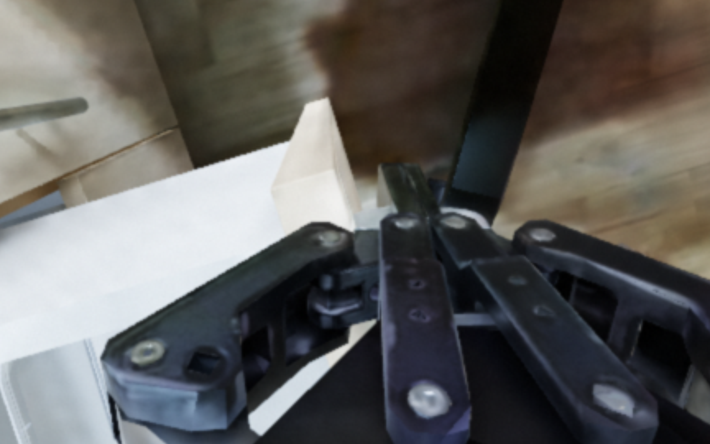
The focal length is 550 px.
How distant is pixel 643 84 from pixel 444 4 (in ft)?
1.06

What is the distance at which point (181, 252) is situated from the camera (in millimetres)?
186

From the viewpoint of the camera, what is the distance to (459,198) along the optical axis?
0.78 m

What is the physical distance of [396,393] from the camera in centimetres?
7.9

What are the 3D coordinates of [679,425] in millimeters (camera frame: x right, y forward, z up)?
(46, 86, -29)

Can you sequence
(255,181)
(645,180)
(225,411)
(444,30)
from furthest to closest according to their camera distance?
(645,180), (444,30), (255,181), (225,411)

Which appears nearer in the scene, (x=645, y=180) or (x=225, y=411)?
(x=225, y=411)

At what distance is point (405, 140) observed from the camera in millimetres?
839

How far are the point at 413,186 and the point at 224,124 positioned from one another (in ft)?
2.33

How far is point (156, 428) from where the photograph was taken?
3.45 inches

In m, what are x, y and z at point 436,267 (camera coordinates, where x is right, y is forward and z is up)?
(0.015, 0.107, -0.008)

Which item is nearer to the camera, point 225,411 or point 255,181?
point 225,411

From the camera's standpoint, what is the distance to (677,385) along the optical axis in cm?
11.6

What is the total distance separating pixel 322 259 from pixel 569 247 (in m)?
0.05

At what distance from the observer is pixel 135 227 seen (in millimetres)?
250

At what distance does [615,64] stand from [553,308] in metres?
0.85

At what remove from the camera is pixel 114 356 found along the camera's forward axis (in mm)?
88

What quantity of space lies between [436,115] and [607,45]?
27.0cm

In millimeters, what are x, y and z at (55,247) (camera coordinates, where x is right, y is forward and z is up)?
(-147, 263, -12)

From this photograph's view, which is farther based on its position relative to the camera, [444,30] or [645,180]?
[645,180]

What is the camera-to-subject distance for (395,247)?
0.12 metres

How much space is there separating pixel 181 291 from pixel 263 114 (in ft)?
2.23

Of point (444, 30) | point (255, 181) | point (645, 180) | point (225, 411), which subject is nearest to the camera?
point (225, 411)
